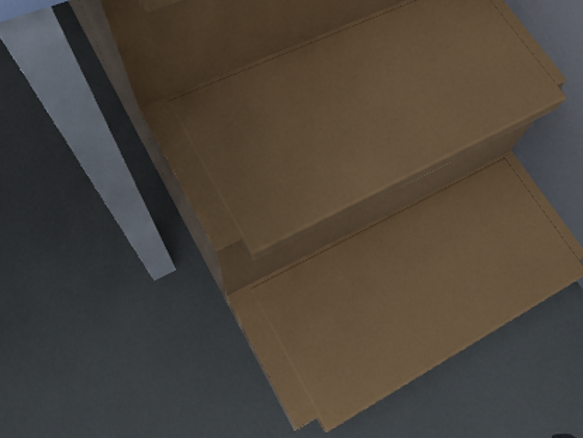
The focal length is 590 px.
What's the spatial distance between point (x=20, y=54) and point (x=104, y=135)?
A: 14.2 centimetres B: 9.6 centimetres
Answer: A: 14.2 centimetres
distance point (x=120, y=175) and point (x=175, y=269)
A: 16.4 centimetres B: 11.0 centimetres C: 36.5 centimetres D: 24.4 centimetres
Answer: C: 36.5 centimetres
does the camera sit more than 40 centimetres from point (x=121, y=197)
A: Yes B: No
Answer: A: Yes
So how far is point (x=21, y=62) from point (x=121, y=197)?
A: 117.4 centimetres B: 12.5 centimetres C: 55.6 centimetres D: 26.3 centimetres
Answer: D: 26.3 centimetres
Point (x=21, y=62) is it farther from camera than point (x=120, y=175)?
A: Yes B: No
Answer: B: No
Tell me the distance from the viewpoint to point (x=104, y=135).
A: 37.0 centimetres B: 58.0 centimetres
Answer: B: 58.0 centimetres
Quick one: depth of point (x=90, y=162)?
A: 33.8 centimetres B: 10.5 centimetres C: 18.8 centimetres D: 60.7 centimetres
Answer: D: 60.7 centimetres
Find how much deeper point (x=175, y=269) is than point (x=20, y=54) in this image.
A: 34.3 centimetres B: 55.0 centimetres
Answer: B: 55.0 centimetres
